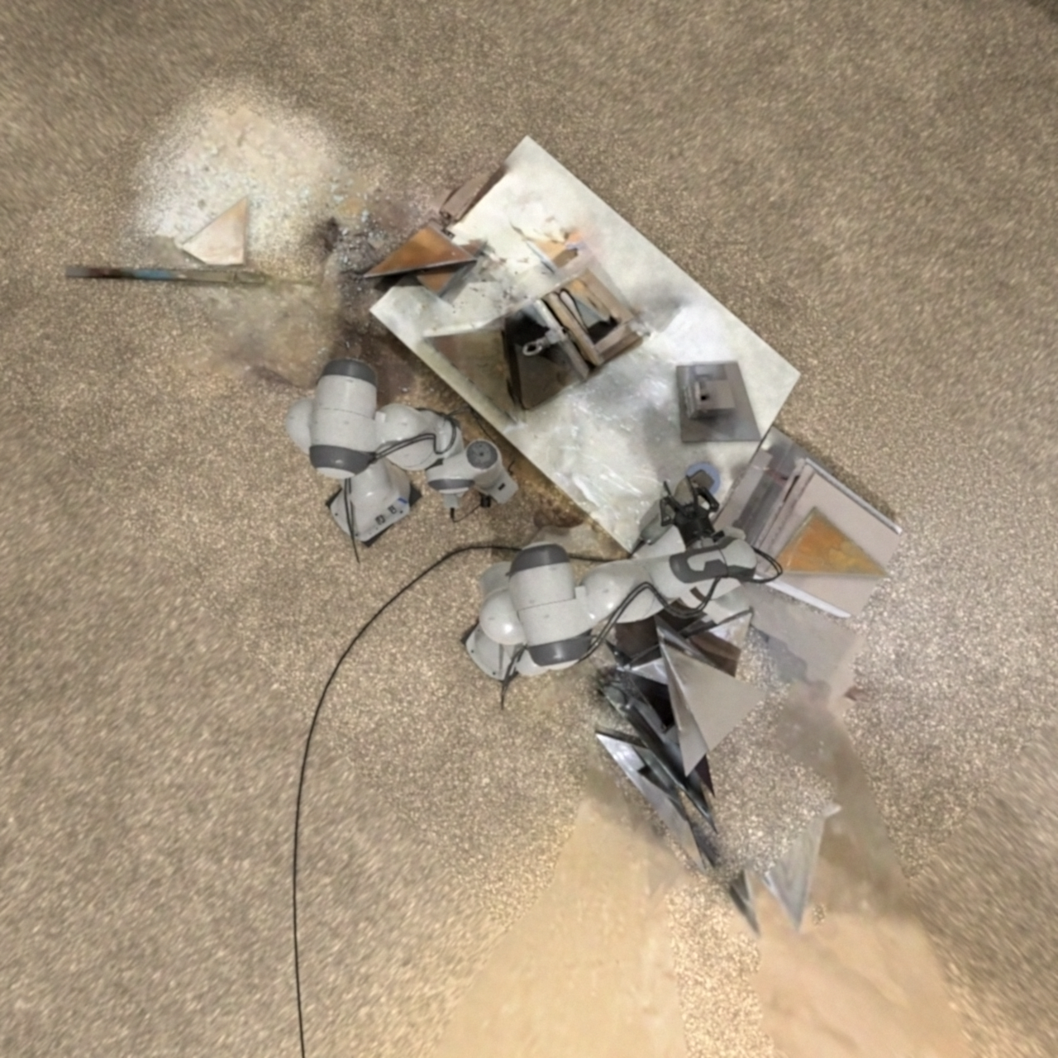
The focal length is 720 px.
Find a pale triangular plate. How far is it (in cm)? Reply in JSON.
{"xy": [228, 249], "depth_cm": 208.1}
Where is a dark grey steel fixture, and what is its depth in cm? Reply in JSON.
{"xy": [722, 388], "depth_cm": 192.7}
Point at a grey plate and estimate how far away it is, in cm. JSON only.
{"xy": [845, 516], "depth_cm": 183.0}
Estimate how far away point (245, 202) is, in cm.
210.7
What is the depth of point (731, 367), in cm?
200.6
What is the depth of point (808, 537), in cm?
180.8
